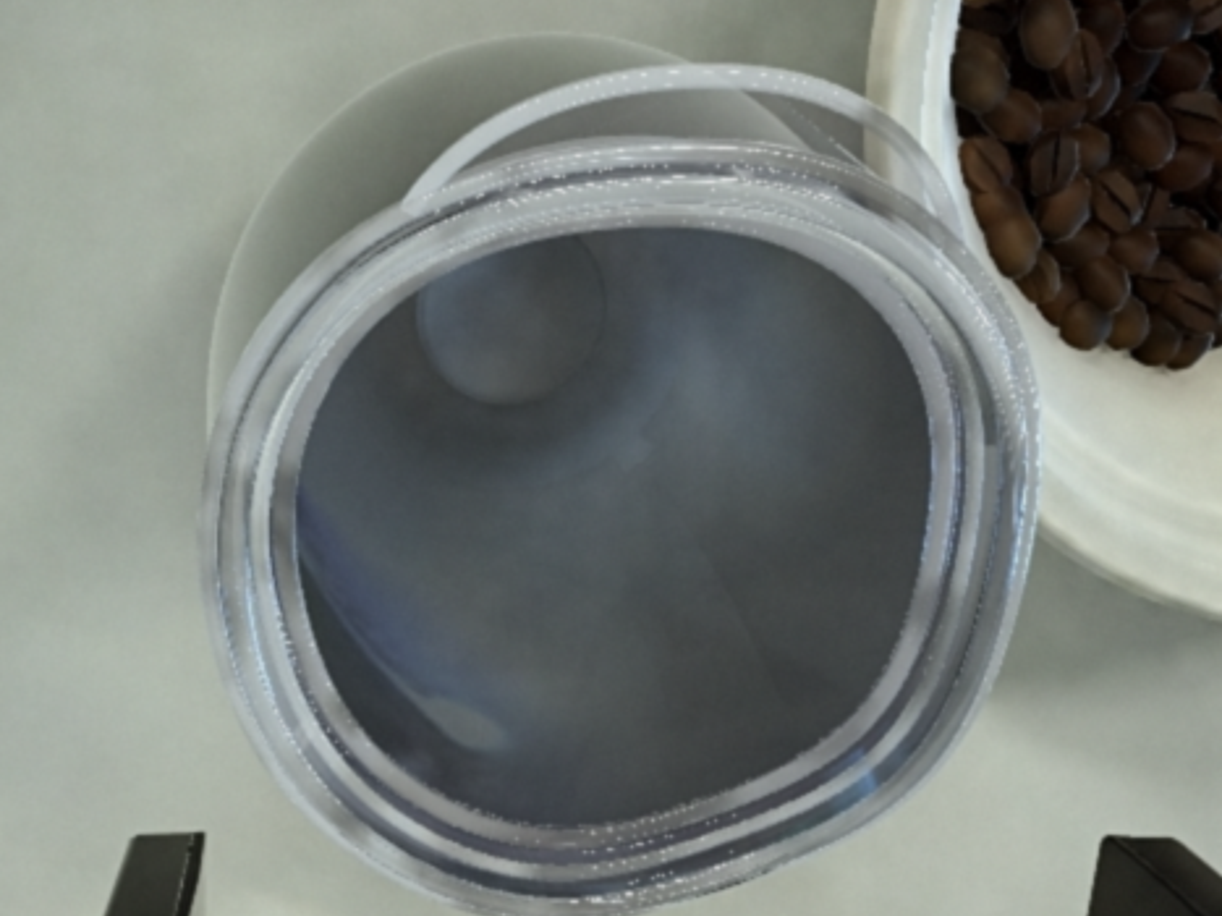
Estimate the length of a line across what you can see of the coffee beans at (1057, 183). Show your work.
Physical size: about 3.0 cm
Edge pixels: (973, 213), (1174, 143)
Size in the image = sqrt((1174 - 973)^2 + (213 - 143)^2) = 213 px
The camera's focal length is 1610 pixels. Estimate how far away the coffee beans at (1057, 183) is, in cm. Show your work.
Depth = focal length * physical size / size in the image = 1610 * 3.0 / 213 = 22.7 cm
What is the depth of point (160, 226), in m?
0.253
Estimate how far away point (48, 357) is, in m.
0.261
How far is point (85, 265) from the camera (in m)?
0.255
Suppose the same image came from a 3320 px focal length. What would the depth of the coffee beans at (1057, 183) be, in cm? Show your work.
Depth = focal length * physical size / size in the image = 3320 * 3.0 / 213 = 46.8 cm
